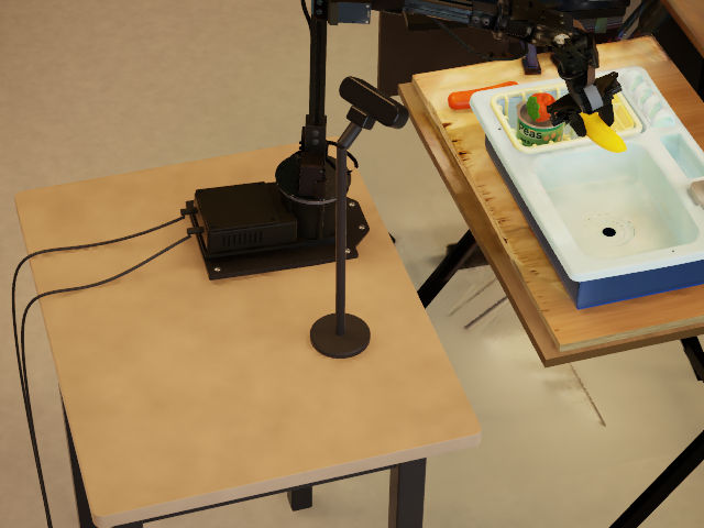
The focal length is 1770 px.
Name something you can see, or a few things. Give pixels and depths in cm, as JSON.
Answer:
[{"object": "yellow dish rack", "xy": [545, 88], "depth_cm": 243.7}]

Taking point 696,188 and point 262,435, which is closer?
point 262,435

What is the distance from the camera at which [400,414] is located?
2131 millimetres

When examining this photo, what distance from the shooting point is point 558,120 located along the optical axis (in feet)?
7.385

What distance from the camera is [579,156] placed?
2.355 metres

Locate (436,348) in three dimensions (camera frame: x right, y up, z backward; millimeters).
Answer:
(105, -105, -2215)

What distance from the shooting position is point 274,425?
211.5 centimetres

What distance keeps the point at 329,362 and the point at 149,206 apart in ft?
1.269

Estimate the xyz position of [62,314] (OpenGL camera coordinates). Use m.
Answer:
(-0.368, -0.064, -2.254)

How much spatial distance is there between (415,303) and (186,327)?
0.965 feet

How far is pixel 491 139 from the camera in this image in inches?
93.41

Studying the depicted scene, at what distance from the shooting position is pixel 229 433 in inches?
82.83

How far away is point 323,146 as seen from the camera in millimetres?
2276

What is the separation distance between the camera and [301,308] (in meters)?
2.266

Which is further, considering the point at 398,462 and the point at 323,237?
the point at 323,237

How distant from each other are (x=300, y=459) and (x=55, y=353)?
0.353m

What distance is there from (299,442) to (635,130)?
64.9 centimetres
